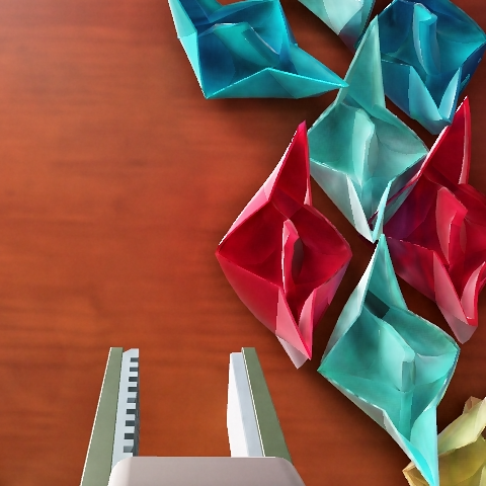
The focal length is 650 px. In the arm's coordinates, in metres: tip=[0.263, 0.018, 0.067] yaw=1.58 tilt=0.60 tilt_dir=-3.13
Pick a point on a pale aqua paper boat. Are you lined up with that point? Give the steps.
Pale aqua paper boat: at (352, 126)
Where the gripper would land if lowered vertically: (177, 381)
Error right in the image ≈ 0.061 m
Error up in the image ≈ 0.086 m
Image right, in the arm's axes = (cos(yaw), sin(yaw)) = (cos(1.58), sin(1.58)) = (-0.009, 1.000)
Image up, in the arm's axes = (-sin(yaw), cos(yaw)) = (-1.000, -0.009)
Move = error right × image right + error up × image up = 0.061 × (-0.009, 1.000) + 0.086 × (-1.000, -0.009) = (-0.087, 0.060) m
Goal = tip + move = (0.263, 0.018) + (-0.087, 0.060) = (0.176, 0.078) m
Distance to move = √((-0.087)² + 0.060²) = 0.106 m
Lined up (within 0.02 m)? 0.106 ≥ 0.02, so no
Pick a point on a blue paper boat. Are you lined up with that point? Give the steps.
Blue paper boat: at (248, 62)
Where the gripper would land if lowered vertically: (177, 381)
Error right in the image ≈ 0.026 m
Error up in the image ≈ 0.111 m
Image right, in the arm's axes = (cos(yaw), sin(yaw)) = (cos(1.58), sin(1.58)) = (-0.009, 1.000)
Image up, in the arm's axes = (-sin(yaw), cos(yaw)) = (-1.000, -0.009)
Move = error right × image right + error up × image up = 0.026 × (-0.009, 1.000) + 0.111 × (-1.000, -0.009) = (-0.111, 0.025) m
Goal = tip + move = (0.263, 0.018) + (-0.111, 0.025) = (0.152, 0.043) m
Distance to move = √((-0.111)² + 0.025²) = 0.114 m
Lined up (within 0.02 m)? 0.114 ≥ 0.02, so no
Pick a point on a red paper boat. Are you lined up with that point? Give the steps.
Red paper boat: at (280, 237)
Where the gripper would land if lowered vertically: (177, 381)
Error right in the image ≈ 0.034 m
Error up in the image ≈ 0.048 m
Image right, in the arm's axes = (cos(yaw), sin(yaw)) = (cos(1.58), sin(1.58)) = (-0.009, 1.000)
Image up, in the arm's axes = (-sin(yaw), cos(yaw)) = (-1.000, -0.009)
Move = error right × image right + error up × image up = 0.034 × (-0.009, 1.000) + 0.048 × (-1.000, -0.009) = (-0.048, 0.034) m
Goal = tip + move = (0.263, 0.018) + (-0.048, 0.034) = (0.215, 0.052) m
Distance to move = √((-0.048)² + 0.034²) = 0.059 m
Lined up (within 0.02 m)? 0.059 ≥ 0.02, so no
